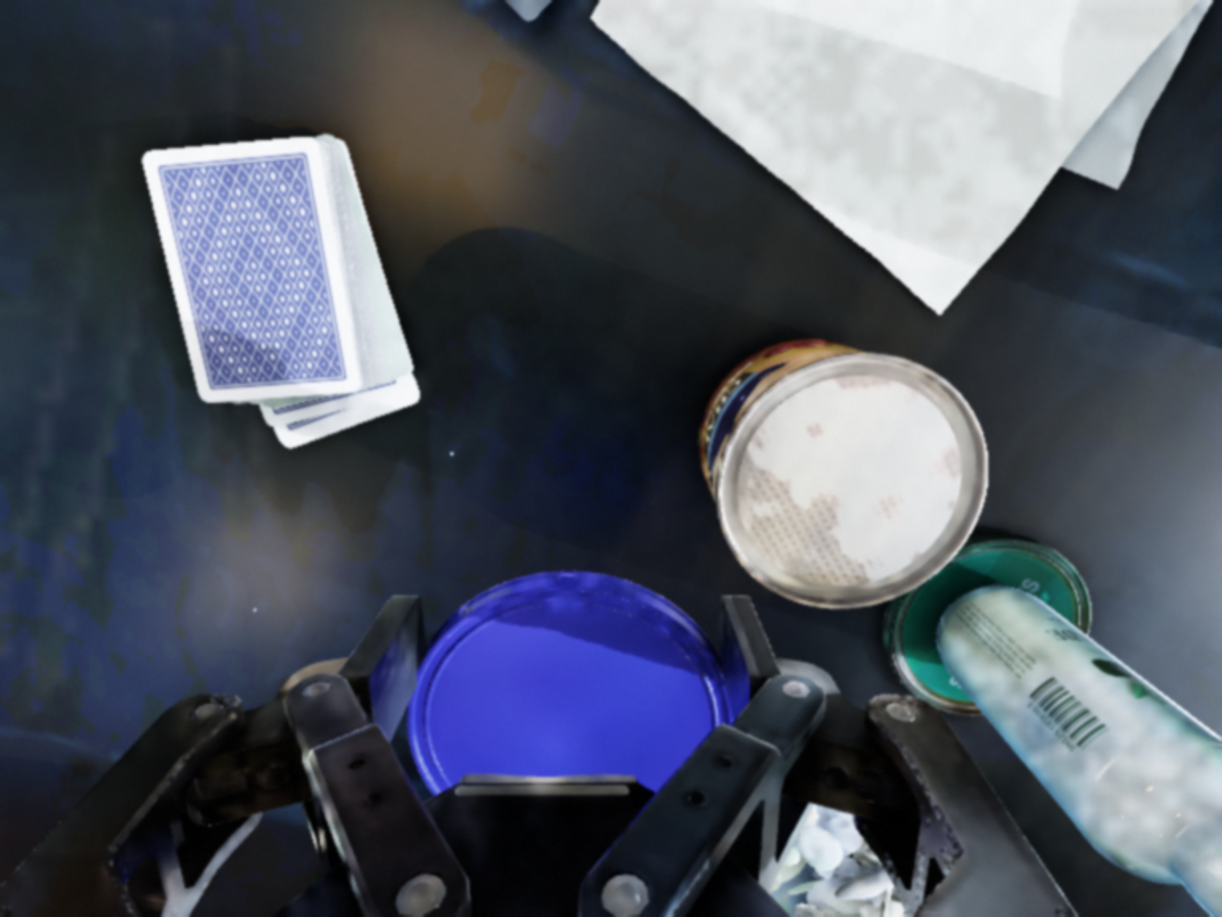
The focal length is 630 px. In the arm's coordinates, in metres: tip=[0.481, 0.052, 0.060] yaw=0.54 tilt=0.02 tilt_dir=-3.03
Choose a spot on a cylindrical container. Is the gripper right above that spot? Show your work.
Cylindrical container: pixel (724, 448)
Spot straight below the gripper: (590, 498)
Offset right in the image: about 0.046 m
Offset up in the image: about 0.040 m
Image right, in the arm's axes = (cos(yaw), sin(yaw)) = (cos(0.54), sin(0.54)) = (0.858, 0.514)
Image up, in the arm's axes = (-sin(yaw), cos(yaw)) = (-0.514, 0.858)
Move = offset right * image right + offset up * image up = 0.046 * (0.858, 0.514) + 0.040 * (-0.514, 0.858) = (0.019, 0.058) m
Goal = tip + move = (0.481, 0.052) + (0.019, 0.058) = (0.500, 0.110) m
Distance to move = sqrt(0.019^2 + 0.058^2) = 0.061 m
Lined up (within 0.02 m)? 0.061 >= 0.02, so no
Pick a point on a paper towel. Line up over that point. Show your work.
Paper towel: pixel (1125, 124)
Spot straight below the gripper: (590, 498)
Offset right in the image: about 0.193 m
Offset up in the image: about 0.144 m
Image right, in the arm's axes = (cos(yaw), sin(yaw)) = (cos(0.54), sin(0.54)) = (0.858, 0.514)
Image up, in the arm's axes = (-sin(yaw), cos(yaw)) = (-0.514, 0.858)
Move = offset right * image right + offset up * image up = 0.193 * (0.858, 0.514) + 0.144 * (-0.514, 0.858) = (0.092, 0.223) m
Goal = tip + move = (0.481, 0.052) + (0.092, 0.223) = (0.573, 0.275) m
Distance to move = sqrt(0.092^2 + 0.223^2) = 0.241 m
Lined up before the move (within 0.02 m)? 0.241 >= 0.02, so no
